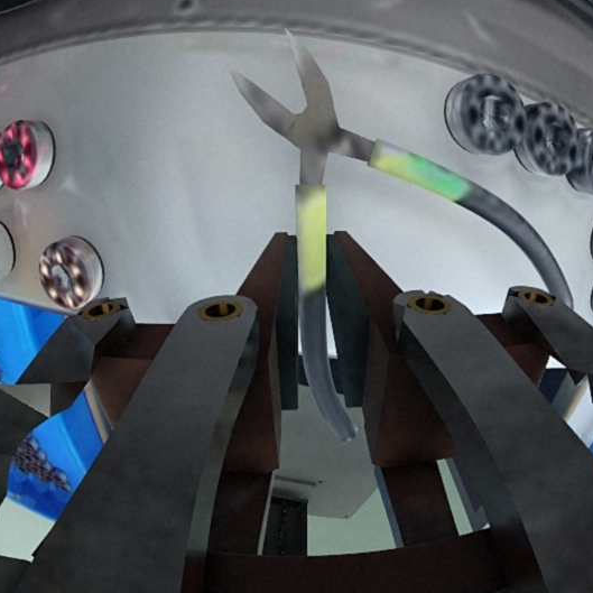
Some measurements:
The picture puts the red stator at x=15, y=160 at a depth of 115 millimetres.
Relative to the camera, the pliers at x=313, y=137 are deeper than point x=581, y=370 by 61 millimetres.
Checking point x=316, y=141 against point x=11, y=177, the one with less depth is point x=316, y=141.
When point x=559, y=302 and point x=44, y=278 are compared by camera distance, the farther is point x=44, y=278.
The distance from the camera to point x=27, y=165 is 111 millimetres.
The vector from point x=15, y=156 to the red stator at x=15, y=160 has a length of 2 millimetres.
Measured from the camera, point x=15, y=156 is 114 millimetres away.
